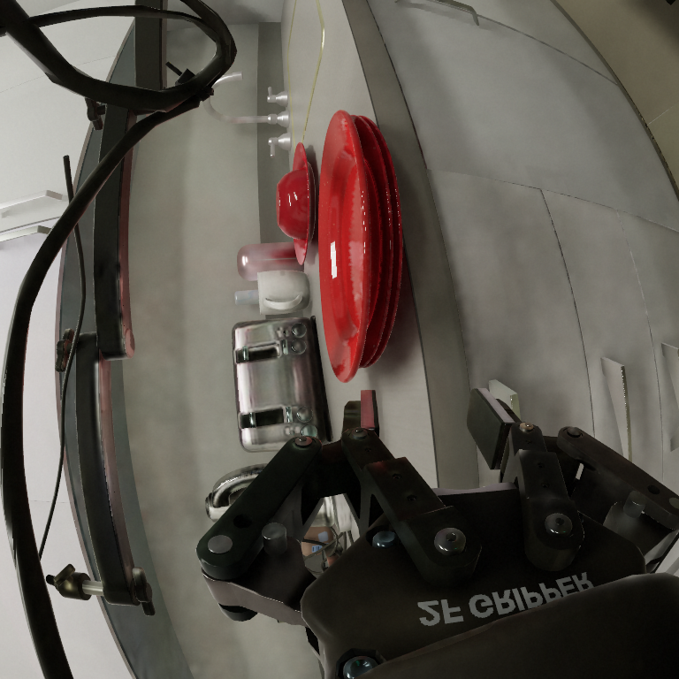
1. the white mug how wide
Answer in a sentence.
The span of the white mug from edge to edge is 112 millimetres.
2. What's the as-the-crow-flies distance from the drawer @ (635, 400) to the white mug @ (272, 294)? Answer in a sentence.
The white mug @ (272, 294) lies at a distance from the drawer @ (635, 400) of about 679 millimetres.
